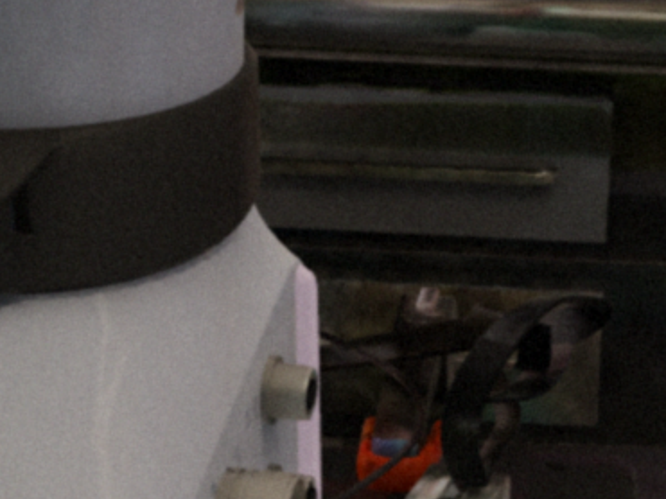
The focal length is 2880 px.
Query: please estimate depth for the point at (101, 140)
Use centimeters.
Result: 67.0
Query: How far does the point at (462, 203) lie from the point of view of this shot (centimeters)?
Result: 109.7
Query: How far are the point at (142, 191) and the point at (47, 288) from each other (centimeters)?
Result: 3.2
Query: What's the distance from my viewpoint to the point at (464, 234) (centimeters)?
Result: 110.2
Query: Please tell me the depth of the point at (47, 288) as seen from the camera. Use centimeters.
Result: 66.5
